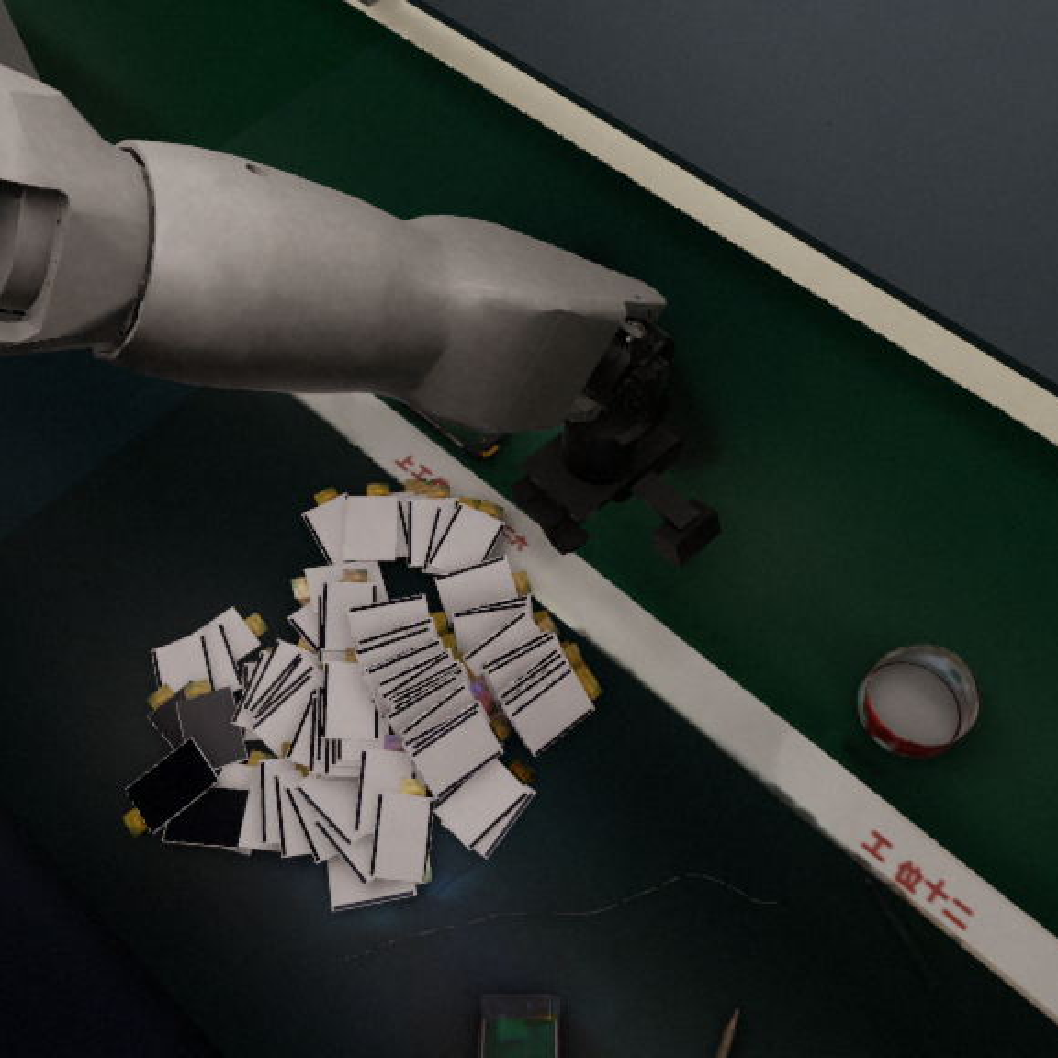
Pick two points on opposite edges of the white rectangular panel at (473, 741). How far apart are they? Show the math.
Physical span ≈ 7.7 cm
Endpoints: (423, 776), (504, 720)
Span in pixels = √((504 - 423)² + (776 - 720)²) = 98 px
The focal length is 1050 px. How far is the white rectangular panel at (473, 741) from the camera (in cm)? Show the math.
Depth = focal length × physical span / span in pixels = 1050 × 7.7 / 98 = 82.5 cm
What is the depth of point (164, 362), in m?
0.46
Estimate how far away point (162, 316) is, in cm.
43.4
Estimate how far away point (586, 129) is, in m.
1.18
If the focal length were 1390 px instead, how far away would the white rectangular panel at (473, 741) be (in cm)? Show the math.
Depth = focal length × physical span / span in pixels = 1390 × 7.7 / 98 = 109.2 cm
